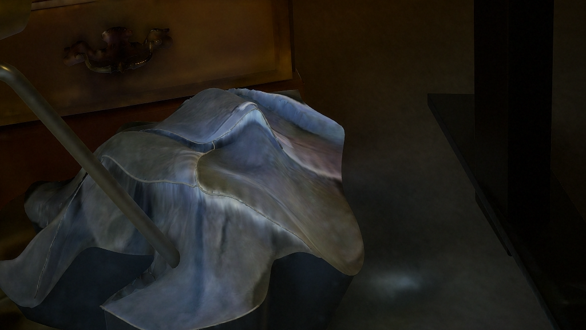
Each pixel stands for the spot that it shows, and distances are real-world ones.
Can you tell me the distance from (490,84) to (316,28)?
569mm

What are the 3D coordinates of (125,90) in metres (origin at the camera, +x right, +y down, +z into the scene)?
(-0.171, -0.076, 2.046)

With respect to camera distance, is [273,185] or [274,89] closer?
[273,185]

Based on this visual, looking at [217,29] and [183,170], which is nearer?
[183,170]

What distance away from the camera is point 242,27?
2.04m

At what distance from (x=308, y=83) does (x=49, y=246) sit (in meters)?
0.51

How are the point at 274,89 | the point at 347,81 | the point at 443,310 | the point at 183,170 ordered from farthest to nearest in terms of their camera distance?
the point at 347,81 → the point at 274,89 → the point at 443,310 → the point at 183,170

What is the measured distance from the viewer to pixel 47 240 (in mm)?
1924

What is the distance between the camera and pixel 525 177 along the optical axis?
1895mm

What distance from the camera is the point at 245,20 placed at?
2042mm

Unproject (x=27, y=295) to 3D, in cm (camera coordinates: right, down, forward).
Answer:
(-25.6, 12.6, 194.1)

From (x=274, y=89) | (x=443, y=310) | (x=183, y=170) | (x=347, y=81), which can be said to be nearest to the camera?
(x=183, y=170)

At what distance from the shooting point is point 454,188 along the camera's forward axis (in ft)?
7.04

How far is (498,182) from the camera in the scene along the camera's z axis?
75.90 inches

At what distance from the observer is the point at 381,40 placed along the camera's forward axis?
94.59 inches

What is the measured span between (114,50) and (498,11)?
41.5 cm

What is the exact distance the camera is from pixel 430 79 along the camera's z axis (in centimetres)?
232.7

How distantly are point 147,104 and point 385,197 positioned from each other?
0.27m

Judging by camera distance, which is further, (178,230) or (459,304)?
(459,304)

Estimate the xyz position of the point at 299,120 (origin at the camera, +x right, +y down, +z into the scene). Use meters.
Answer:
(0.006, -0.043, 1.958)

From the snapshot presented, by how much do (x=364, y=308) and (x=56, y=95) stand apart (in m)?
0.38

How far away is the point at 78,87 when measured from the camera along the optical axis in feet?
6.66

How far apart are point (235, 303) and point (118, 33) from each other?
36.8 cm
